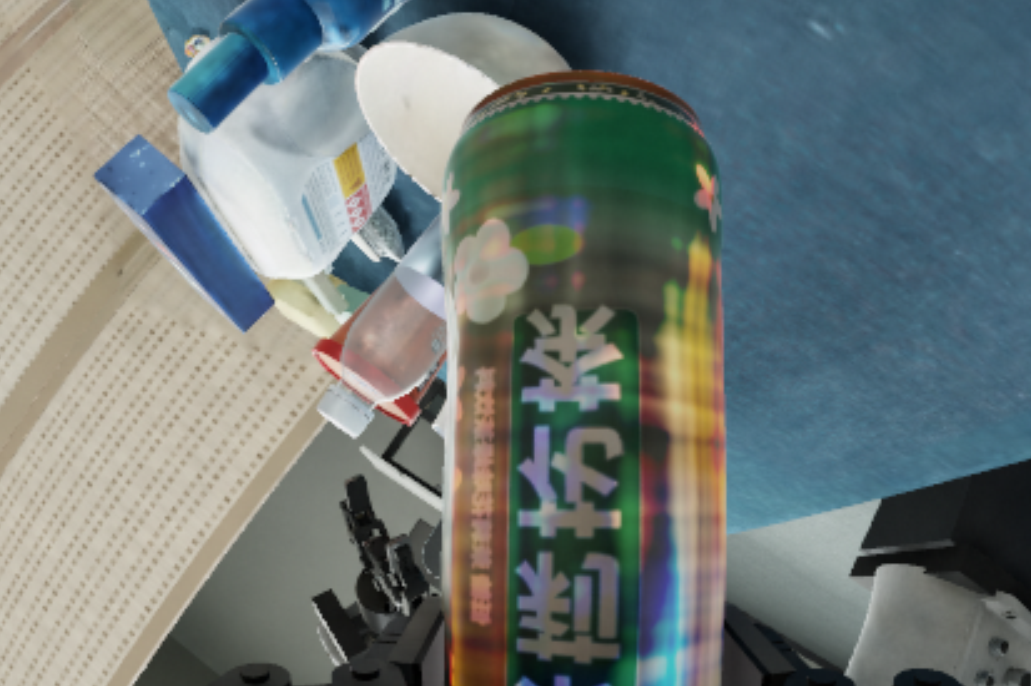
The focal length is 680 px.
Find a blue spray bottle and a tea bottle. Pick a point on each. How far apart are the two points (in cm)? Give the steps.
Blue spray bottle: at (313, 3), depth ≈ 16.1 cm
Tea bottle: at (602, 437), depth ≈ 11.2 cm
Gap in the image plane ≈ 14.3 cm
Depth gap = 16.1 − 11.2 = 4.9 cm
Distance = √(gap in the image plane² + depth gap²) = √(14.3² + 4.9²) = 15.1 cm
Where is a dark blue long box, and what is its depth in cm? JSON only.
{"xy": [136, 173], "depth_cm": 28.8}
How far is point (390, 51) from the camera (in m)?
0.271
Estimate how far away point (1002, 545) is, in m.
0.470
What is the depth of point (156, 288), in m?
0.990
